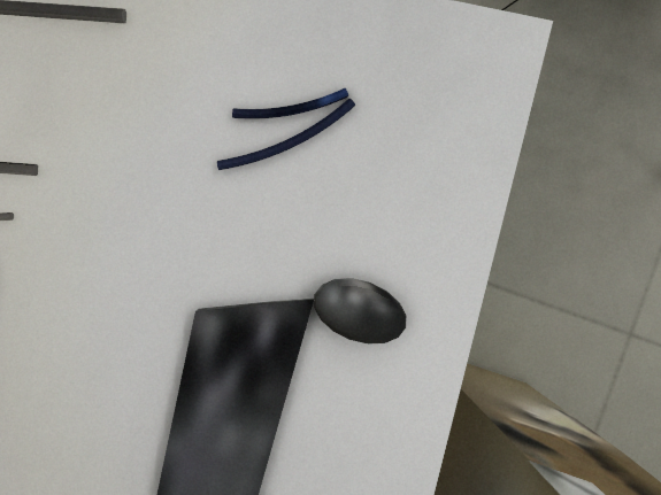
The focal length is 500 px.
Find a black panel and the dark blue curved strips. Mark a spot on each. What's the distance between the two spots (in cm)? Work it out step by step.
Black panel: pixel (260, 364), depth ~ 50.2 cm
Dark blue curved strips: pixel (329, 120), depth ~ 50.6 cm
Offset across the image ~ 25.4 cm
Depth offset = 50.6 - 50.2 = 0.4 cm
Distance = sqrt(offset across the image**2 + depth offset**2) = sqrt(25.4**2 + 0.4**2) = 25.4 cm
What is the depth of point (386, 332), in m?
0.48
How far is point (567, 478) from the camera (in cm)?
63.0
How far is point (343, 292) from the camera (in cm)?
48.2
